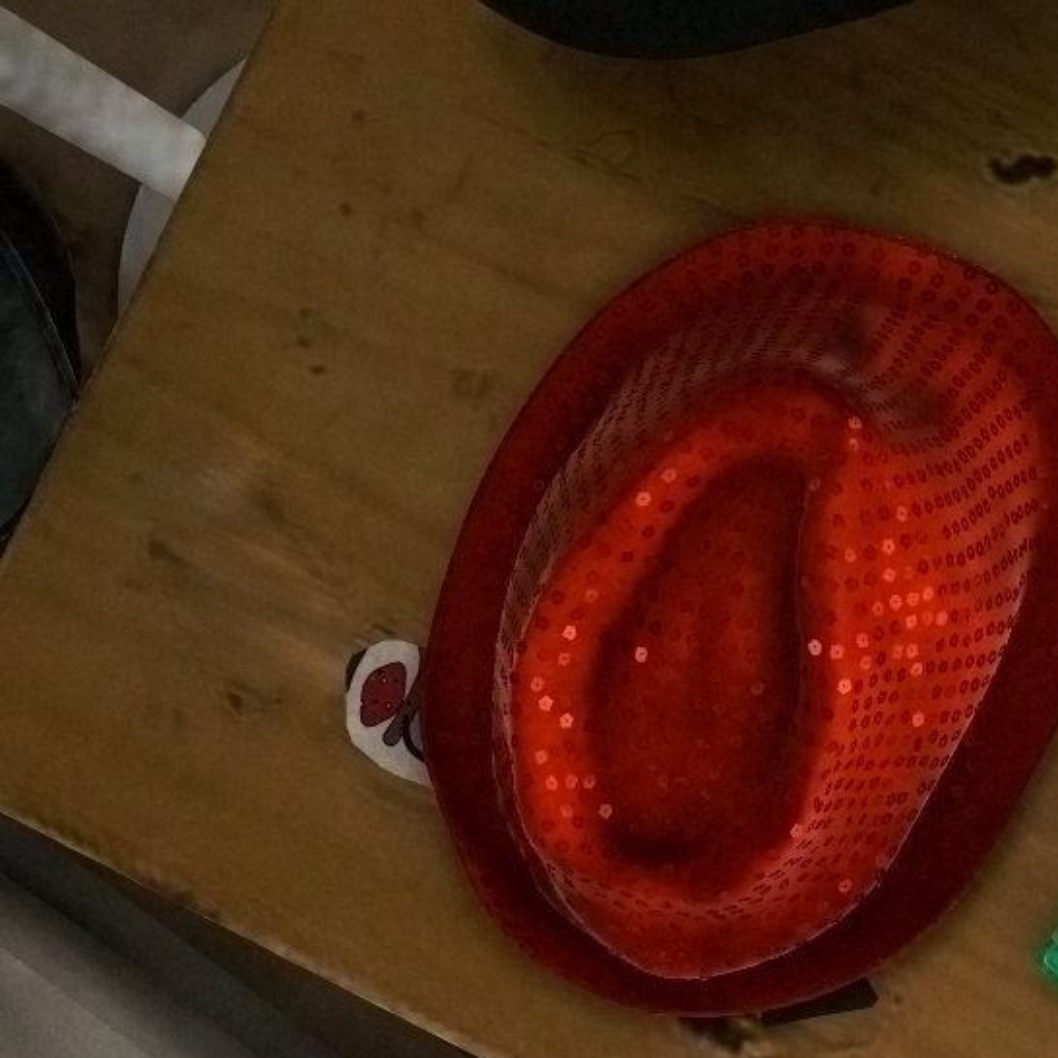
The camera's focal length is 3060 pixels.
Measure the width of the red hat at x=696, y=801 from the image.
0.205 meters
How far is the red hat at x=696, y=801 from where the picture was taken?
0.922 meters
